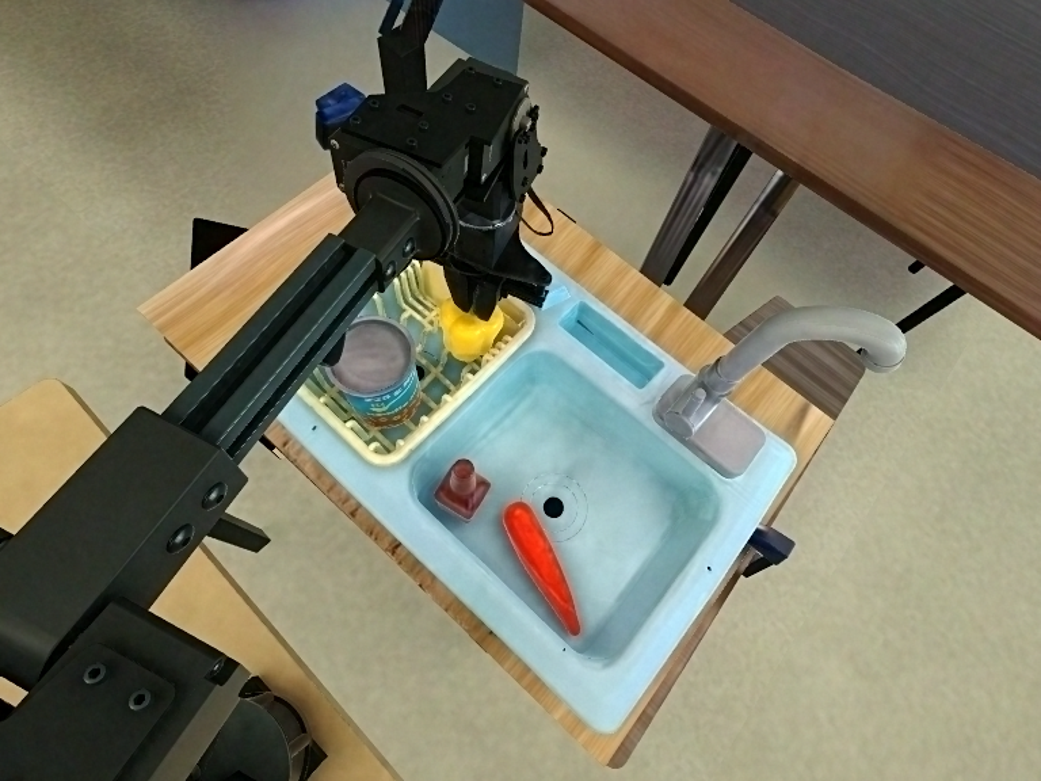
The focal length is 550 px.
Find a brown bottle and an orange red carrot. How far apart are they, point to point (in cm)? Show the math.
Brown bottle: pixel (468, 483), depth ≈ 38.0 cm
Orange red carrot: pixel (517, 524), depth ≈ 43.6 cm
Offset in the image plane ≈ 5.4 cm
Depth offset = 43.6 - 38.0 = 5.6 cm
Total distance = √(offset in the image plane² + depth offset²) = √(5.4² + 5.6²) = 7.8 cm
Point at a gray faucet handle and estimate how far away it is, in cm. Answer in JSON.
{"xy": [679, 423], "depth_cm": 40.4}
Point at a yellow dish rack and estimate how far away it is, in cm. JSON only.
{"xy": [427, 278], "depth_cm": 49.5}
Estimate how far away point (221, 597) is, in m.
0.471
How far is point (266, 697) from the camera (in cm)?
41.2
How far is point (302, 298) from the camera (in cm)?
19.3
